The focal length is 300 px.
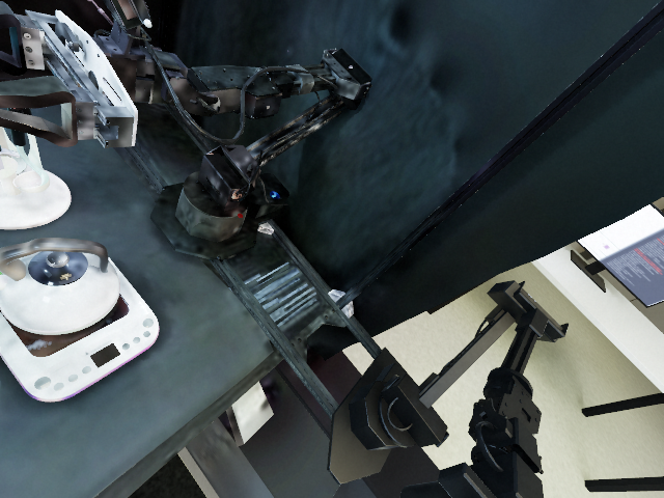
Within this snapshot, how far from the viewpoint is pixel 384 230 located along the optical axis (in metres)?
0.56

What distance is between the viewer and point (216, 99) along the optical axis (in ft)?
1.21

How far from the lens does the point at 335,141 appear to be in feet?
1.98

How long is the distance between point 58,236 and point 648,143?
0.84 metres

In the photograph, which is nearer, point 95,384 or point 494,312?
point 95,384

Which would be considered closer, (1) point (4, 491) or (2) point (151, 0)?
(1) point (4, 491)

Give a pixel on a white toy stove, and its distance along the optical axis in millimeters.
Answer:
[59, 367], 369 millimeters

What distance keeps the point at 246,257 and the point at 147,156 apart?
12.86 inches

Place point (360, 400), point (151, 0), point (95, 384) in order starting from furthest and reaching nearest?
point (151, 0)
point (360, 400)
point (95, 384)

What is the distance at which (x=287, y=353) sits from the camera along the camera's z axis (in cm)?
54.2

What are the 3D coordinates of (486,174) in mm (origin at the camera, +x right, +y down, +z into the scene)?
(209, -101, 401)

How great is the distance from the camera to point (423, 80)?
1.407 feet

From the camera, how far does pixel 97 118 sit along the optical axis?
265mm

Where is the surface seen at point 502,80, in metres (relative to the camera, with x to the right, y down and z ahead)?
(0.215, -0.212, 0.372)

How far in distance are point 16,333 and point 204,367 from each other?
0.23 m

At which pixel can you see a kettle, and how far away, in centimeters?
(39, 308), 35.0 centimeters

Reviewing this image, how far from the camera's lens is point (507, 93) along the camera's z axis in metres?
0.38

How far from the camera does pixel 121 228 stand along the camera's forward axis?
0.54 meters

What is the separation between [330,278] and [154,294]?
37.7 centimetres
